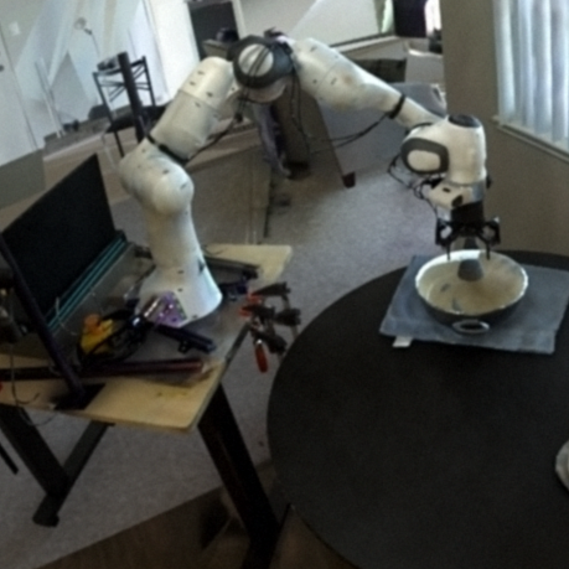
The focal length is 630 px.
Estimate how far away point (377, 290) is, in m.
1.64
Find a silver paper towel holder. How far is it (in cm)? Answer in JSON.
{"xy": [564, 451], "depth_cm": 114.7}
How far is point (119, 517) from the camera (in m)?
2.05
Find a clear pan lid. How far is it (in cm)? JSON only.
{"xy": [438, 282], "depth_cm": 148.1}
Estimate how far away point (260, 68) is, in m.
1.16
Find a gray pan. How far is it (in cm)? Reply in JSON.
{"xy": [465, 324], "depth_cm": 136.9}
